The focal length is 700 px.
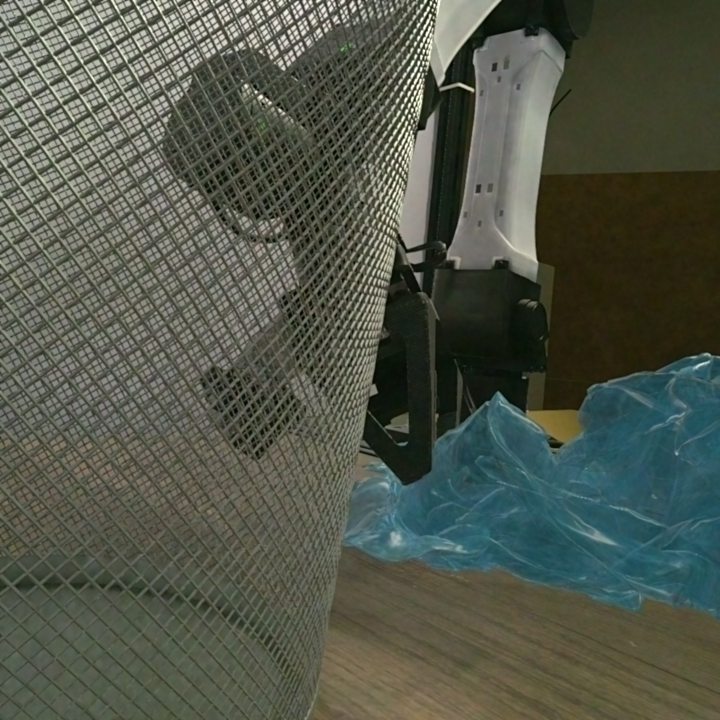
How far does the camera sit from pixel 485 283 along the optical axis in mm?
540

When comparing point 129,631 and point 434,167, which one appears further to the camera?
point 434,167

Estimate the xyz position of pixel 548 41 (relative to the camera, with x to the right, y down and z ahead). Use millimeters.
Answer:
(149, -251, 549)

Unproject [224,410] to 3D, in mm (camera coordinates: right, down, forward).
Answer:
(-24, 9, 125)

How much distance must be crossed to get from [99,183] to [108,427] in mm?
38

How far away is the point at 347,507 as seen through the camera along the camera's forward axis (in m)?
0.18

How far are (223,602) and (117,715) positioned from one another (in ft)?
0.49

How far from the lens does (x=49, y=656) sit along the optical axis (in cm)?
21.8

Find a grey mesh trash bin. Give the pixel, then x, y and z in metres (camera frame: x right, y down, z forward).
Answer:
(103, 666), at (-0.079, 0.094, 0.214)

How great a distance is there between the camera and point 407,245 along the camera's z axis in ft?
3.13

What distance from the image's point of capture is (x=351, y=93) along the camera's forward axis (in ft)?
0.45

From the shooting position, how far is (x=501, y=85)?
0.56 metres

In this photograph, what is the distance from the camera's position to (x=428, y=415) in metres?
0.30

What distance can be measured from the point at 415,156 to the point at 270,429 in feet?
2.86

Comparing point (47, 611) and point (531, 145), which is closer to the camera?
point (47, 611)

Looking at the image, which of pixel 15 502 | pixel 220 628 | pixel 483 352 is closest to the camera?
pixel 15 502

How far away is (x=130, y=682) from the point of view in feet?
0.40
